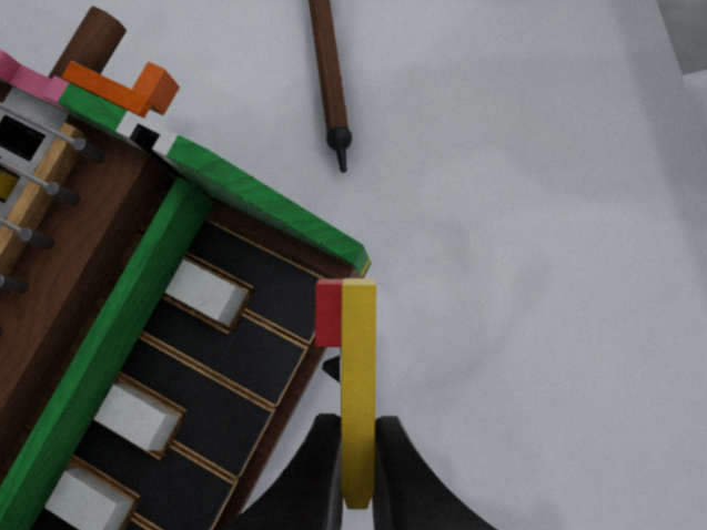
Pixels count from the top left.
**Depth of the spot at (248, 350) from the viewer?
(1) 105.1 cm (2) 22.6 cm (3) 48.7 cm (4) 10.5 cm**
(2)

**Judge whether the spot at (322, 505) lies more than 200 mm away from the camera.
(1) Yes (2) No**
(2)

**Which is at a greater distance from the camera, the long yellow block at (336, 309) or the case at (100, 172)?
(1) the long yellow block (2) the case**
(2)

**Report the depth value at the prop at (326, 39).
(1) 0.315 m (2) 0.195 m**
(1)

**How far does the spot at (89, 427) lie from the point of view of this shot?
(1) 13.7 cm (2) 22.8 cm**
(2)

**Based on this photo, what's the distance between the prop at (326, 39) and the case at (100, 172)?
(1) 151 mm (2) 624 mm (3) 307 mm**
(1)

